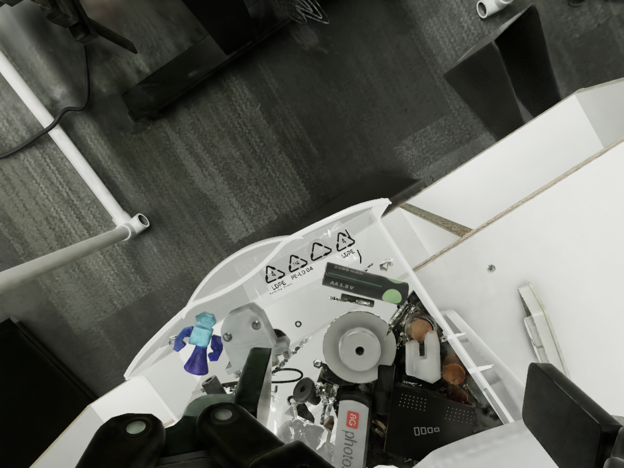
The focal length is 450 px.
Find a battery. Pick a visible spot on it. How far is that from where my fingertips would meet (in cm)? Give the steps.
Where the fingertips would meet: at (391, 362), depth ≈ 16.3 cm
Battery: at (371, 290), depth ≈ 25.5 cm
Ahead = object depth − fingertip depth = 25.5 − 16.3 = 9.2 cm
Right of the fingertips ≈ 0.5 cm
Down from the fingertips ≈ -1.5 cm
Distance = √(ahead² + right² + down²) = √(9.2² + 0.5² + (-1.5)²) = 9.3 cm
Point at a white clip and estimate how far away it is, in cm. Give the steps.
Location: (426, 362)
Opposite edges: (405, 357), (439, 357)
Apparent size = 439 − 405 = 34 px
Real size ≈ 1.9 cm
Depth = focal length × real size / apparent size = 450 × 1.9 / 34 = 25.1 cm
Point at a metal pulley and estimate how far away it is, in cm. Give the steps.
Location: (347, 340)
Opposite edges: (332, 371), (385, 321)
Apparent size = √((385 − 332)² + (371 − 321)²) = 73 px
Real size ≈ 4.3 cm
Depth = focal length × real size / apparent size = 450 × 4.3 / 73 = 26.5 cm
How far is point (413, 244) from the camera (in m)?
0.684
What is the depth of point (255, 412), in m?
0.113
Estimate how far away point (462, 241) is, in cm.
38.0
